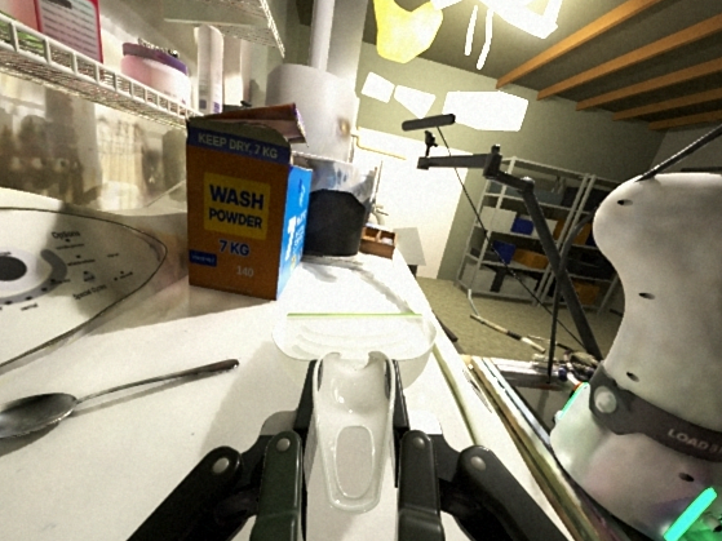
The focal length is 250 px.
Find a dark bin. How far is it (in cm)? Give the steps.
Location: (328, 195)
Edge pixels: (333, 160), (333, 256)
Span in pixels = 256 - 160 = 96 px
Physical span ≈ 27.0 cm
Distance = focal length * physical span / span in pixels = 250 * 27.0 / 96 = 70.3 cm
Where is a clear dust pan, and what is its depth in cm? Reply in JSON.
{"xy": [367, 333], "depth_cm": 32.7}
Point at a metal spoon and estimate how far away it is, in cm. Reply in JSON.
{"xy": [47, 412], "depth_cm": 21.0}
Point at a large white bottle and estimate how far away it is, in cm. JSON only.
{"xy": [211, 34], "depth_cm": 57.2}
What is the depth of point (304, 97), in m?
1.440
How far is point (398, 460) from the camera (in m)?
0.087
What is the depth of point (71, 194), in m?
0.608
